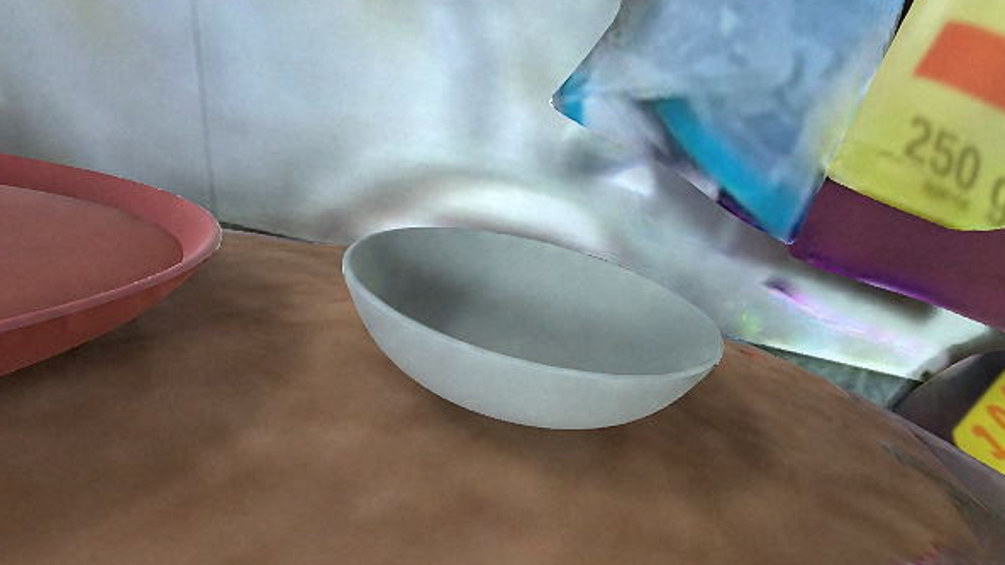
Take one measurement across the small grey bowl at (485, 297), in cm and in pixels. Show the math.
Actual span ≈ 9.2 cm
Edge pixels: (350, 292), (708, 372)
Span in pixels = √((708 - 350)² + (372 - 292)²) = 367 px
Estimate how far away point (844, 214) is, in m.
0.21
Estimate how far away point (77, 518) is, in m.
0.07
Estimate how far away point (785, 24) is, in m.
0.17
